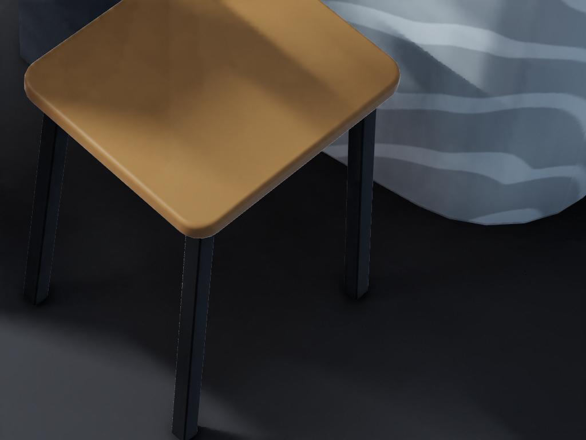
Question: Is the stool at (210,82) more than 2 meters from where the picture was taken?
[A] Yes
[B] No
Answer: A

Question: Guess how far the spot at (468,203) is from the lens.
[A] 1.6 meters
[B] 3.0 meters
[C] 5.9 meters
[D] 0.8 meters
Answer: B

Question: hey which is further back, the spot at (441,150) or the spot at (196,140)
[A] the spot at (441,150)
[B] the spot at (196,140)
Answer: A

Question: What depth would a depth sensor at the camera report for the spot at (186,93)?
[A] 0.3 meters
[B] 1.2 meters
[C] 0.6 meters
[D] 2.6 meters
Answer: D

Question: Is distance camera to the spot at (150,181) smaller than 4 meters?
[A] No
[B] Yes
Answer: B

